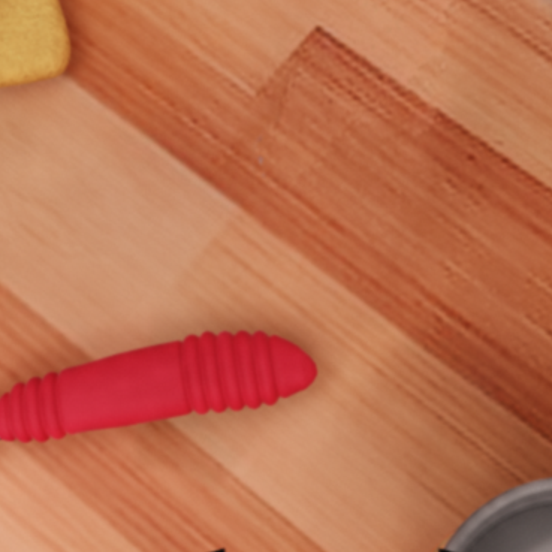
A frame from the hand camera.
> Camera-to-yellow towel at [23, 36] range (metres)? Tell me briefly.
0.291 metres, roughly.
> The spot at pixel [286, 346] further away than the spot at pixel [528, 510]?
yes
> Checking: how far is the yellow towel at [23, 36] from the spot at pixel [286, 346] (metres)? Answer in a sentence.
I get 0.125 metres.
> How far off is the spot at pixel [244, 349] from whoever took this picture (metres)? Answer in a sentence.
The spot at pixel [244, 349] sits about 0.252 metres away.
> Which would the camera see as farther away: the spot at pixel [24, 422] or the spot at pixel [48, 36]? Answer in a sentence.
That would be the spot at pixel [48, 36].
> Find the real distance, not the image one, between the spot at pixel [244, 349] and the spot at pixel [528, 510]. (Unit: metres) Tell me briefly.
Around 0.087 metres.
